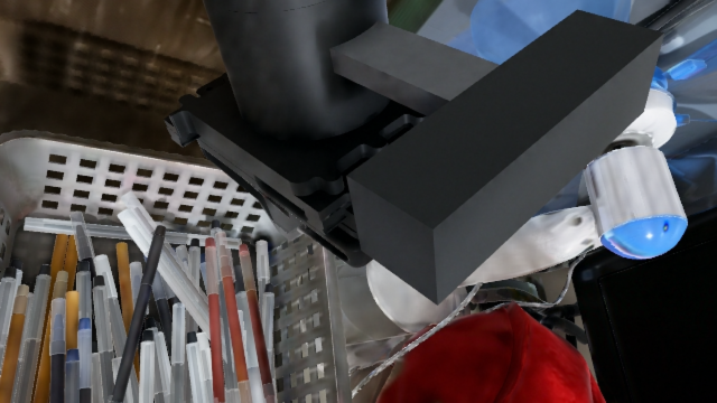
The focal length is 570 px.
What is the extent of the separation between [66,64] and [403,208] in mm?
411

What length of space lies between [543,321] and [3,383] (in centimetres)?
42.4

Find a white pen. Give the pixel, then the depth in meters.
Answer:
[175, 356], 0.358 meters

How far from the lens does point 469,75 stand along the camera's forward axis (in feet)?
0.480

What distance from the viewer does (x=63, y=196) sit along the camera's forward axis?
0.365 m

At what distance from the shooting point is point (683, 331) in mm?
433

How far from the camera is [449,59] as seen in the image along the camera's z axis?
0.153 m

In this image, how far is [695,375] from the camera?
16.51 inches

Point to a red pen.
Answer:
(223, 246)

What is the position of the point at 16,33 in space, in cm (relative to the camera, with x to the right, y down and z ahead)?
(-24.5, -12.1, 40.7)

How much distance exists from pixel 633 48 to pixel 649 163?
0.219 m

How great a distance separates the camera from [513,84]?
140 mm

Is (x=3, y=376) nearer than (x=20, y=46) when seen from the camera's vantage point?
Yes

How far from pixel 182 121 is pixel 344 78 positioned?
0.239 ft

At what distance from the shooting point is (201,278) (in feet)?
1.346

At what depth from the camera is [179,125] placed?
213mm

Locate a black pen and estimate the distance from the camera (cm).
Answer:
(133,331), 33.7 cm

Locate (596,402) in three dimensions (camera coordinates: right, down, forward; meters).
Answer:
(0.170, 0.144, 0.407)

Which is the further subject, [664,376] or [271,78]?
[664,376]
